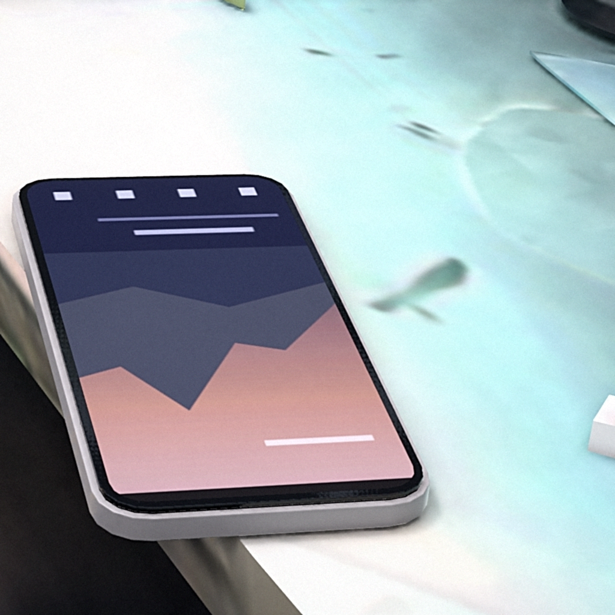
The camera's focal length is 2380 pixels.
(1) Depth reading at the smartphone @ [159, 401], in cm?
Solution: It's 51.0 cm away.
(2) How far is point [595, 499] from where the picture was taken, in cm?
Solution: Point [595, 499] sits about 50.8 cm away.
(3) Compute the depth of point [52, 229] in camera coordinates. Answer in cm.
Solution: Roughly 57.2 cm.
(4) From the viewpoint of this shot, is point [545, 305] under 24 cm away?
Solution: No
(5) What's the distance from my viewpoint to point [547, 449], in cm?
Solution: That's 52.3 cm.
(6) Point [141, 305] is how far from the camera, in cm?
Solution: Around 54.4 cm.
